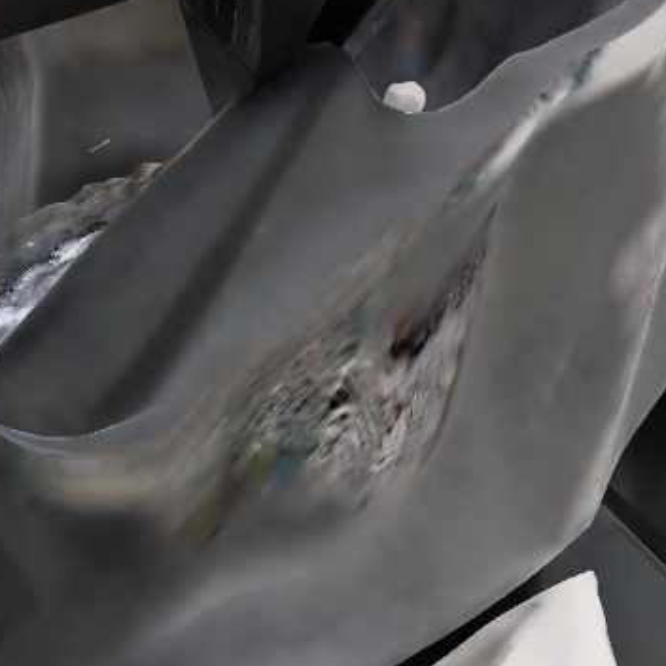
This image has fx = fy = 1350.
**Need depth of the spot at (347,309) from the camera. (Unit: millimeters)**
approximately 249 millimetres

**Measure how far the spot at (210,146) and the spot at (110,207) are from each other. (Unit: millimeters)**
approximately 86 millimetres

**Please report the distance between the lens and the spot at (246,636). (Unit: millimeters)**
approximately 287 millimetres

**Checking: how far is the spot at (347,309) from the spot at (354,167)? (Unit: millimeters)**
approximately 40 millimetres

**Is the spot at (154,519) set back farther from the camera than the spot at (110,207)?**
no

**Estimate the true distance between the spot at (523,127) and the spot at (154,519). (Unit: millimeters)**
approximately 101 millimetres

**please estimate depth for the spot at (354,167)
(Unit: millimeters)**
approximately 276 millimetres

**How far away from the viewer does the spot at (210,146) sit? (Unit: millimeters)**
approximately 291 millimetres

